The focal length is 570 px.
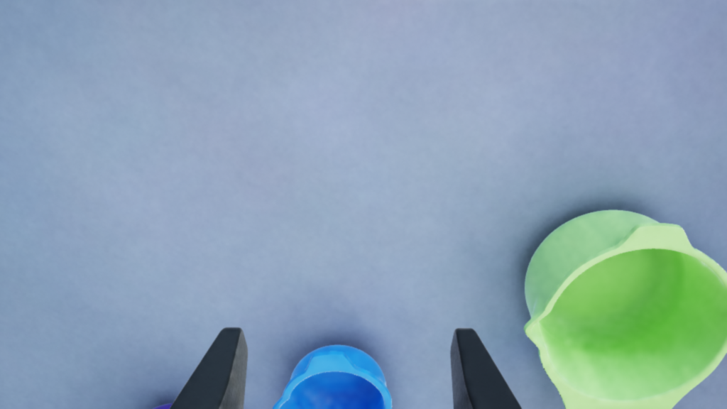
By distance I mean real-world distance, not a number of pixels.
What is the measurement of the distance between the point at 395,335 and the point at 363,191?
83mm

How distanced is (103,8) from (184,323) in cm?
15.6

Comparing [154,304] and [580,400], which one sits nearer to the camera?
[580,400]

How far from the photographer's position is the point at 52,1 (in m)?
0.233

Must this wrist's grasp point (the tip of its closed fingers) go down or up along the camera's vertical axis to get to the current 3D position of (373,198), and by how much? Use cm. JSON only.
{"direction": "up", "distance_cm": 3.3}

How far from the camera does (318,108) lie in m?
0.248

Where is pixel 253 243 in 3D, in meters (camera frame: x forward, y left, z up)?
(0.276, 0.053, -0.019)

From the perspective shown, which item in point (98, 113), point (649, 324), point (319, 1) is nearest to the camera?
point (319, 1)

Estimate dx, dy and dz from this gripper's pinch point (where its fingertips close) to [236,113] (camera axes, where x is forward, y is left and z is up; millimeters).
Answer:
(125, 53, 70)

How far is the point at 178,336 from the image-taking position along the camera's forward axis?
29.9 cm

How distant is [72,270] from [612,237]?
0.833 ft

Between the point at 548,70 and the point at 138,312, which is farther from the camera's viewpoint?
the point at 138,312

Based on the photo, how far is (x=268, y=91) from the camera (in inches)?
9.68

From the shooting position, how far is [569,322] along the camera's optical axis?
11.21 inches

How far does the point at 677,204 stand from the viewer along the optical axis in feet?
0.860

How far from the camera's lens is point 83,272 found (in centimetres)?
28.4

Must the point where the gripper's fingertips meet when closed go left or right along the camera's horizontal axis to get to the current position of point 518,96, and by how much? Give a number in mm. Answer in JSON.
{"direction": "right", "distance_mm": 70}

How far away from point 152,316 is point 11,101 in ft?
0.399

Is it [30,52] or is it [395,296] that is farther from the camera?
[395,296]

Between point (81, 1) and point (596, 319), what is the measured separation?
0.278 metres

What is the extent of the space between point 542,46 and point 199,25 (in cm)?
14.3

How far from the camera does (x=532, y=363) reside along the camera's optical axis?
300mm

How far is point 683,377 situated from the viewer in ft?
0.800

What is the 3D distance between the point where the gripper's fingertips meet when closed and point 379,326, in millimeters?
172

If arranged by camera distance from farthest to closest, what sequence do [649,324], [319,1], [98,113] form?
[649,324] → [98,113] → [319,1]

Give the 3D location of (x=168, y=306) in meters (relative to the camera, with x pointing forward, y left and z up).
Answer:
(0.291, 0.100, -0.052)

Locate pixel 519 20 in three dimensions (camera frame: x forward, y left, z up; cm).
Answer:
(23.2, -6.4, 7.5)
